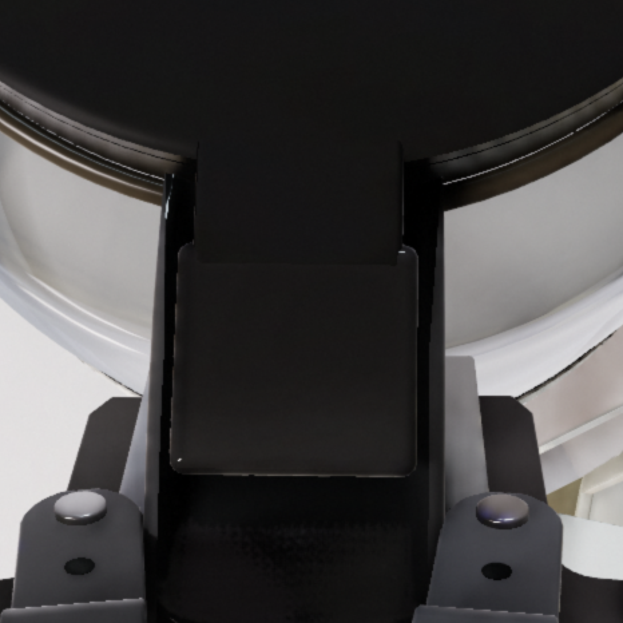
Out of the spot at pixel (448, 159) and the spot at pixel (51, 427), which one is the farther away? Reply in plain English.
The spot at pixel (51, 427) is the more distant one.
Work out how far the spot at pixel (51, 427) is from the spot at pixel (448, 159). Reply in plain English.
Close to 22.3cm.
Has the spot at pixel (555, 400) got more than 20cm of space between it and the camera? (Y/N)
Y.
